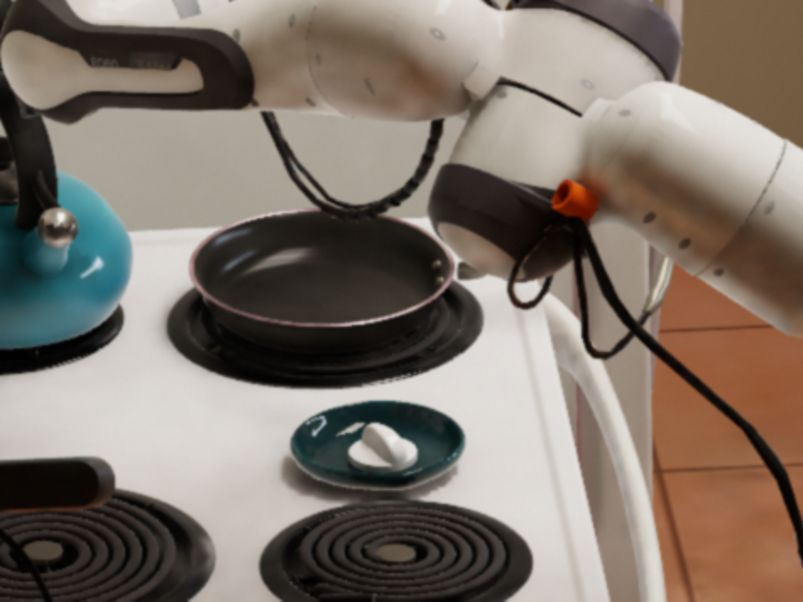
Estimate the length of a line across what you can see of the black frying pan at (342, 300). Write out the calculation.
Actual size: about 20.0 cm
Opposite edges: (193, 280), (450, 280)
Size in pixels = 450 - 193 = 257 px
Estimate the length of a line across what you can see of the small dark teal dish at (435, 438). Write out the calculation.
Actual size: about 12.9 cm
Opposite edges: (289, 445), (464, 445)
Size in pixels = 464 - 289 = 175 px
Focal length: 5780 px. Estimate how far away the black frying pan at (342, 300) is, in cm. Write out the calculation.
Distance from the camera = focal length * actual size / size in pixels = 5780 * 20.0 / 257 = 449.8 cm
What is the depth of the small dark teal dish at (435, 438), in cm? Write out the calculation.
Distance from the camera = focal length * actual size / size in pixels = 5780 * 12.9 / 175 = 426.1 cm
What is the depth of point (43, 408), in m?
4.40
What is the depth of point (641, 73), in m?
3.93
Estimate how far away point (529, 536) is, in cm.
416.2
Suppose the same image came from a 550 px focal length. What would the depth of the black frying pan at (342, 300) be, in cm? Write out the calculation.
Distance from the camera = focal length * actual size / size in pixels = 550 * 20.0 / 257 = 42.8 cm
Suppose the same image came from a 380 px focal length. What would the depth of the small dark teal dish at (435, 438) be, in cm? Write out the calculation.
Distance from the camera = focal length * actual size / size in pixels = 380 * 12.9 / 175 = 28.0 cm
